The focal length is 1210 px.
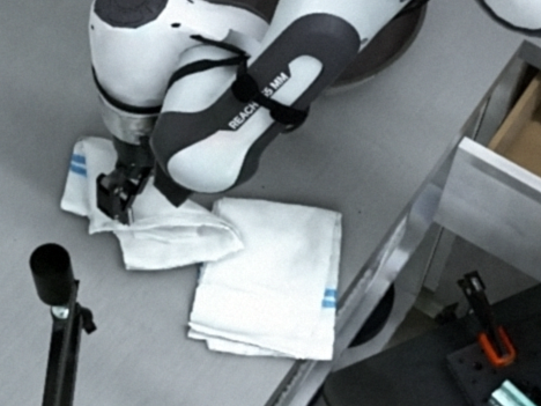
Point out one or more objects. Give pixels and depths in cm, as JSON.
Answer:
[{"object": "white towel", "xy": [242, 305], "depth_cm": 136.6}]

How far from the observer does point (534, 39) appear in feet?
5.258

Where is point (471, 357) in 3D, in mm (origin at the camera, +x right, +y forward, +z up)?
(218, 1312, -169)

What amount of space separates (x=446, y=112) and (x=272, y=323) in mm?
375

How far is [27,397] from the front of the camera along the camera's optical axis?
131.6 cm

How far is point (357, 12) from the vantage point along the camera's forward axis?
0.959 m

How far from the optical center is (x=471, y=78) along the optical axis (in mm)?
1566

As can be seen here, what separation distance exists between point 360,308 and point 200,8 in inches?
32.93

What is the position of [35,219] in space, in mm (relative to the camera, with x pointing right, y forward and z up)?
(-278, 1430, -19)

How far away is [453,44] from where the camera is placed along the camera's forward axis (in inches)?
62.69

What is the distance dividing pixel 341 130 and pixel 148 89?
417mm

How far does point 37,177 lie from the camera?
1.460 m

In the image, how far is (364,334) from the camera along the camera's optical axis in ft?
7.093

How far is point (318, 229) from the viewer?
1400mm
